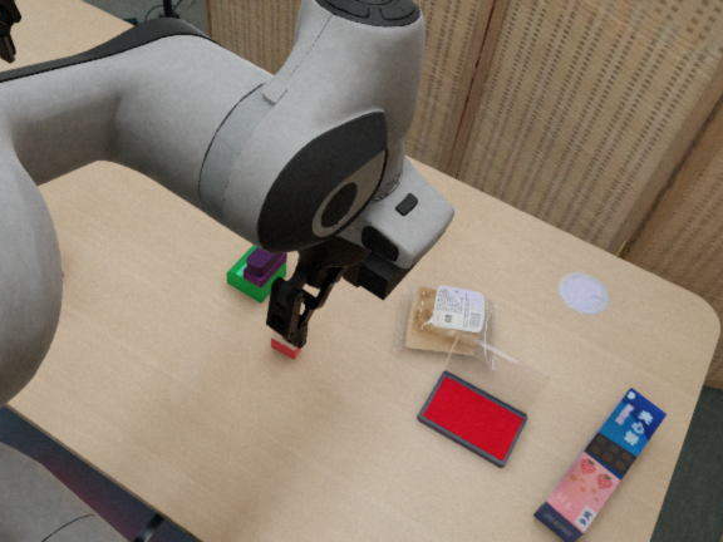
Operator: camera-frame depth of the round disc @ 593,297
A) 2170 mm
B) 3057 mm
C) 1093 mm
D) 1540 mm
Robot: C) 1093 mm
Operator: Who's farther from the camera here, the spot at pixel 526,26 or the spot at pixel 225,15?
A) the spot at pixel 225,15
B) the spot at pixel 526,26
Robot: A) the spot at pixel 225,15
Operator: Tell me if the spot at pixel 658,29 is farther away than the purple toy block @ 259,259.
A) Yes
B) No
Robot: A) Yes
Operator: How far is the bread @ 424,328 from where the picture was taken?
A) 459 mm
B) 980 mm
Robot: B) 980 mm
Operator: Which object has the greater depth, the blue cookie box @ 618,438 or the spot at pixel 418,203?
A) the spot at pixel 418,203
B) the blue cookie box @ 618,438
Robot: B) the blue cookie box @ 618,438
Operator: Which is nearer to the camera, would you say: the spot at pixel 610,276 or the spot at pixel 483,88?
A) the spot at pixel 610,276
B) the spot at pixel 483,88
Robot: A) the spot at pixel 610,276
